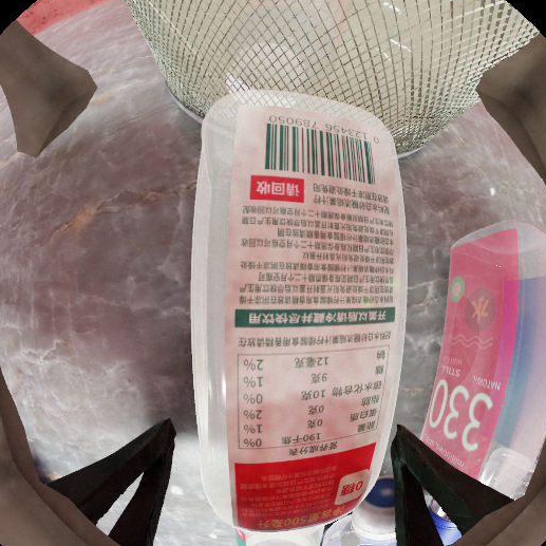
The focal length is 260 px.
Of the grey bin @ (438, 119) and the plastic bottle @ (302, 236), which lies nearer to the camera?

the plastic bottle

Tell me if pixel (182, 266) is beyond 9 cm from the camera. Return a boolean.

true

